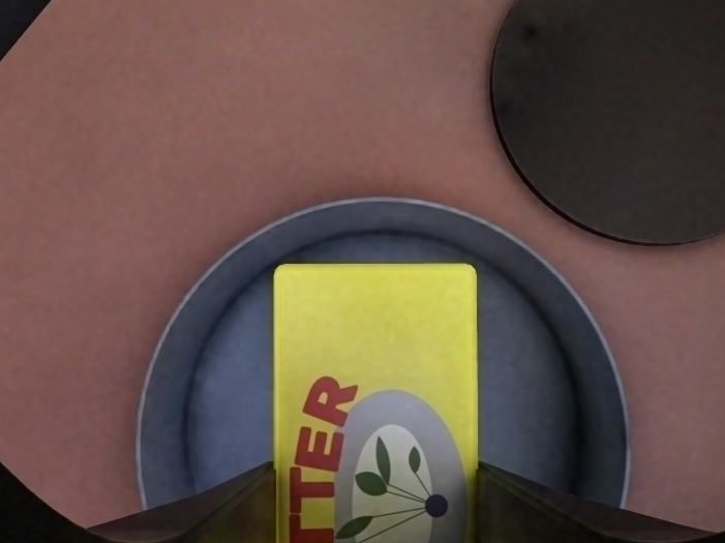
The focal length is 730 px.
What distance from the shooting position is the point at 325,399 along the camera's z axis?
0.12 meters

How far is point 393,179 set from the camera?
0.22m

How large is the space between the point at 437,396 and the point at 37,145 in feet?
0.54

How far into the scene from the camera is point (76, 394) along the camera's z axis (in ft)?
0.70

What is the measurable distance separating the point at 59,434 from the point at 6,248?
2.31 inches

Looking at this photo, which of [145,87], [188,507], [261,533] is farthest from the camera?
[145,87]

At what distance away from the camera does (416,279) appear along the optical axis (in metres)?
0.12

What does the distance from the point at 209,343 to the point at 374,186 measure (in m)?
0.07

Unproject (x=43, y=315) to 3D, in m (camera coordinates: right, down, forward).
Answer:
(-0.096, 0.013, 0.218)

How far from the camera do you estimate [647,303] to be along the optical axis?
0.21 m

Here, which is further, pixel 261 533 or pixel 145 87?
pixel 145 87

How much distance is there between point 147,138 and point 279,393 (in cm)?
13.0

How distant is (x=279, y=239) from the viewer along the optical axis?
0.19 m

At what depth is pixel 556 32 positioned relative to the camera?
221 mm

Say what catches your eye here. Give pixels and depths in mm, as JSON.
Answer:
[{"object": "yellow butter", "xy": [368, 501], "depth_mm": 121}]

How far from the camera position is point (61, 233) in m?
0.22

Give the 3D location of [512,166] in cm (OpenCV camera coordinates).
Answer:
(4.5, -3.2, 22.0)

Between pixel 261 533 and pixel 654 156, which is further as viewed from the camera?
pixel 654 156
